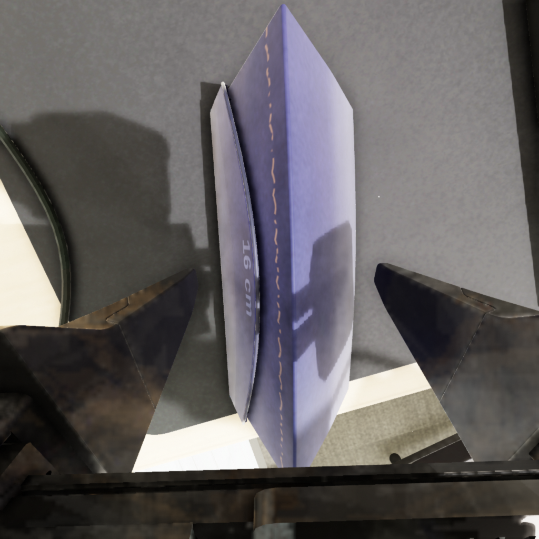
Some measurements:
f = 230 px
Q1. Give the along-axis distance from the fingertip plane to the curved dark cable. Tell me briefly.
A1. Still 1.2 centimeters.

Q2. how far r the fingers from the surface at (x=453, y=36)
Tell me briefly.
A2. Approximately 14.6 centimeters.

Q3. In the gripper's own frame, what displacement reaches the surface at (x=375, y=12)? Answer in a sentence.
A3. In the end effector's own frame, reaching the surface at (x=375, y=12) takes a move of 4.4 centimeters to the right, 11.4 centimeters up and 6.0 centimeters forward.

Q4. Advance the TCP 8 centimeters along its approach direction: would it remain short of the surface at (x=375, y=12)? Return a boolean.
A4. false

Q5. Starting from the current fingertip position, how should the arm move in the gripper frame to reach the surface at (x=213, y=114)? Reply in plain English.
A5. 3.5 centimeters to the left, 7.0 centimeters up and 3.6 centimeters forward, relative to the hand.

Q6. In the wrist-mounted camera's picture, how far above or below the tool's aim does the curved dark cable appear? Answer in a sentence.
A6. Go 1.7 centimeters down.

